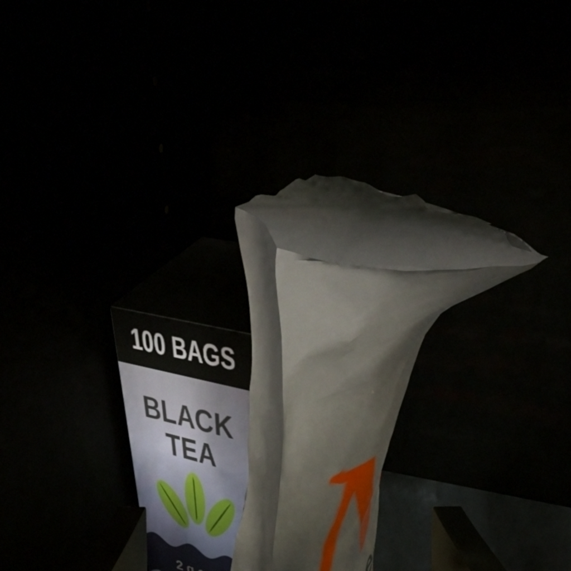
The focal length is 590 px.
400 mm — is point (170, 192) closer than that to the camera? (Y/N)
Y
How far do you reckon point (170, 192) is from point (531, 74)? Tell me briefly.
In the real scene, point (170, 192) and point (531, 74) are separated by 186 mm, point to point.
Find the distance between point (150, 549) and the camera. Tell me briefly.
The distance between the lens and point (150, 549) is 321 mm.
If I drew a straight line from point (356, 556) to point (3, 308), how long would it be? Tell me briefly.
The distance from point (356, 556) to point (3, 308) is 139 mm.
